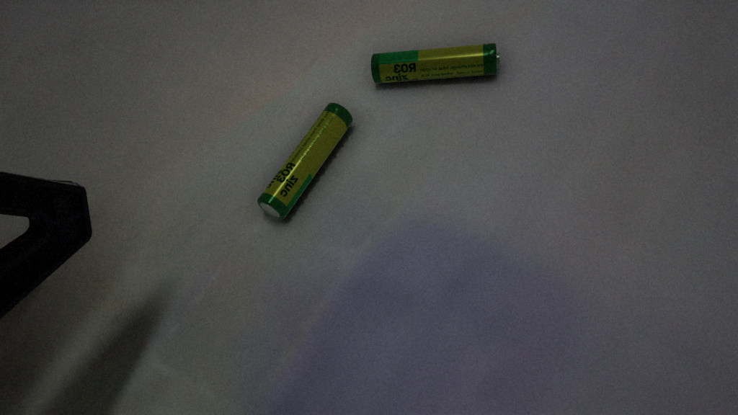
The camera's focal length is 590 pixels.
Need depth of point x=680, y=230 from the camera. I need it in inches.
6.2

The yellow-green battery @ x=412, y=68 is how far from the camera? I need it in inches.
7.9

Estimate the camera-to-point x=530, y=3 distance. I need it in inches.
8.5

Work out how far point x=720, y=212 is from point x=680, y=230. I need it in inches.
0.5

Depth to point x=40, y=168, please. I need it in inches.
8.8

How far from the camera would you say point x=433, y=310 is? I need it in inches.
6.3

